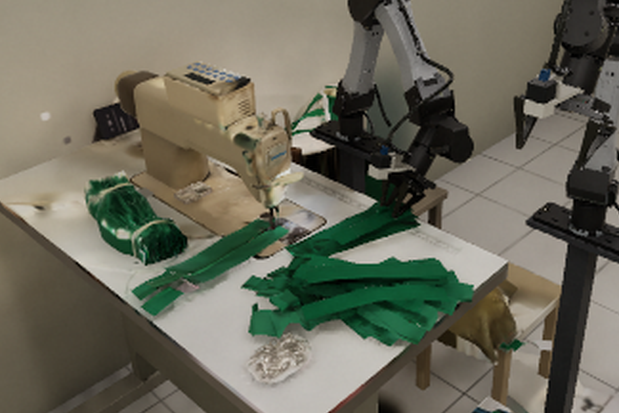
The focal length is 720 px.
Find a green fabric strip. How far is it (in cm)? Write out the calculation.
Position in the image: (421, 293)
Edge pixels: (302, 308), (444, 289)
Size in pixels = √((444 - 302)² + (308 - 289)²) = 143 px
Actual size ≈ 25.0 cm
Distance = focal length × actual size / size in pixels = 720 × 25.0 / 143 = 125.9 cm
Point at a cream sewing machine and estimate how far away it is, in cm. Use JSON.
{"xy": [190, 98], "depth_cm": 141.2}
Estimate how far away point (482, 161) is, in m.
3.22
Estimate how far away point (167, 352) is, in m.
1.79
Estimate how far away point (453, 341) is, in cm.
169.9
